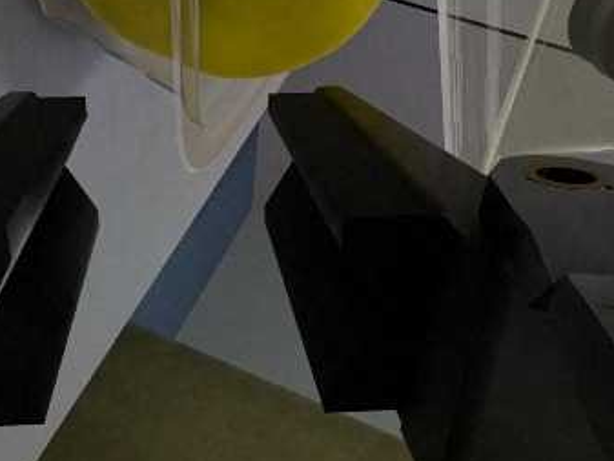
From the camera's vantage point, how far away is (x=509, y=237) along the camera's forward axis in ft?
0.144

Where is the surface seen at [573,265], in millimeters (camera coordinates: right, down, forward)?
(14, 2, 37)

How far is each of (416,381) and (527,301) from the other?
0.076 ft

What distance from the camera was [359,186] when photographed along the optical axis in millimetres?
64

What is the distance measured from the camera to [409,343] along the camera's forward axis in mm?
62

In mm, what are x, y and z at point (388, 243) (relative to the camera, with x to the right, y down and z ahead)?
(7, 2, 58)

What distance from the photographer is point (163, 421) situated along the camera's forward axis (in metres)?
0.345

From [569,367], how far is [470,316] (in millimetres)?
17

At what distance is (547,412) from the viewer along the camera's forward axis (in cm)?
5.2

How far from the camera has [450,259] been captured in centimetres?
5.3

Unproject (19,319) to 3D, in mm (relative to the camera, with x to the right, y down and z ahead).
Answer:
(-30, 9, 63)

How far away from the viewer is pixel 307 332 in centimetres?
7.4

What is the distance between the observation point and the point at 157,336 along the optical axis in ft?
1.348

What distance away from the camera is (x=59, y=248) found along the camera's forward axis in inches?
3.24
